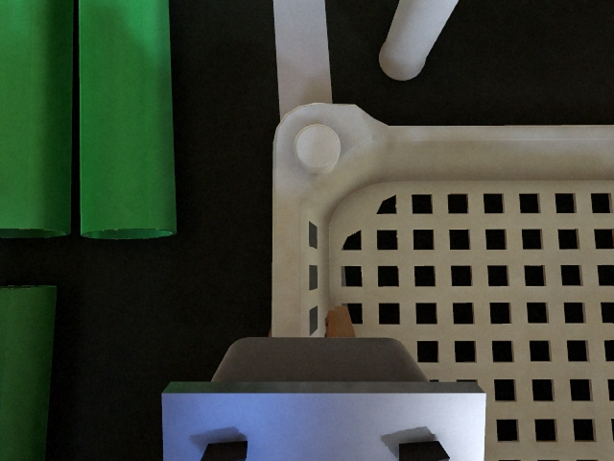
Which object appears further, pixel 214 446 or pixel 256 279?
pixel 256 279

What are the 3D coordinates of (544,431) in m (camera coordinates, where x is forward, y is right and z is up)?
(0.137, 0.089, -0.075)

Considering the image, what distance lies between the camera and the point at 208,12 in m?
0.155

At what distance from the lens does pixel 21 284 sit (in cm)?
14.3

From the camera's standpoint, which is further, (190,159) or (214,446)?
(190,159)

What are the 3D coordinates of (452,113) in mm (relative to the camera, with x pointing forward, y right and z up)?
(151, 60, 48)

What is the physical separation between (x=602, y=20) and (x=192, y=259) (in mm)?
198

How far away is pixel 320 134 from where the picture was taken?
0.335 ft

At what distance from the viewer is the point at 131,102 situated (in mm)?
121

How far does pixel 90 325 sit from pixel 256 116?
104 millimetres

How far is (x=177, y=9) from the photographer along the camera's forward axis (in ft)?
0.510

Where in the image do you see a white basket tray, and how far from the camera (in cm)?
[364,159], 12.2 cm

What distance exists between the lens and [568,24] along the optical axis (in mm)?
155

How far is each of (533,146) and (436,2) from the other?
5.9 cm

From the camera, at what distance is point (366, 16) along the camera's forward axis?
15.5cm

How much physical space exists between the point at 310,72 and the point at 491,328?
0.124 metres

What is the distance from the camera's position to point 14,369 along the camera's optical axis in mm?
116

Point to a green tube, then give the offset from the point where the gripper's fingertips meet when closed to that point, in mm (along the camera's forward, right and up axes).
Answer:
[141, 91], offset (2, -57, 77)

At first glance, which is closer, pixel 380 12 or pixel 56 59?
pixel 56 59
